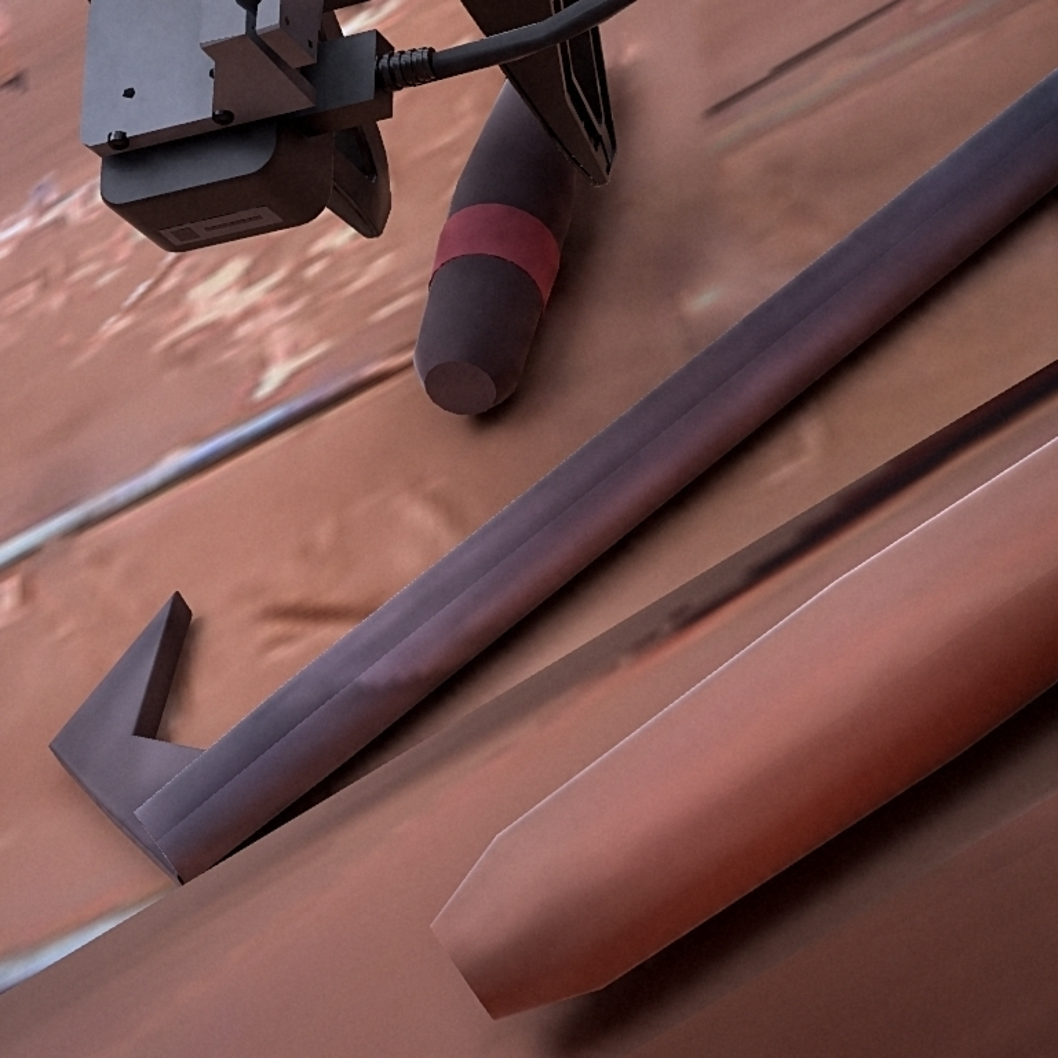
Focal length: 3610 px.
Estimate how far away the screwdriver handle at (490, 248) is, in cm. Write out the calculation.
Physical span ≈ 2.8 cm
Edge pixels: (441, 232), (557, 270)
Apparent span = √((557 − 441)² + (270 − 232)²) = 122 px
Distance = focal length × physical span / apparent span = 3610 × 2.8 / 122 = 82.9 cm
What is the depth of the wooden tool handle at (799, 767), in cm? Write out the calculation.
Physical span ≈ 2.9 cm
Edge pixels: (729, 659), (841, 831)
Apparent span = √((841 − 729)² + (831 − 659)²) = 205 px
Distance = focal length × physical span / apparent span = 3610 × 2.9 / 205 = 51.1 cm
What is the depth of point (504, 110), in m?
0.84
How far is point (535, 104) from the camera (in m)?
0.79
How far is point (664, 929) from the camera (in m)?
0.50
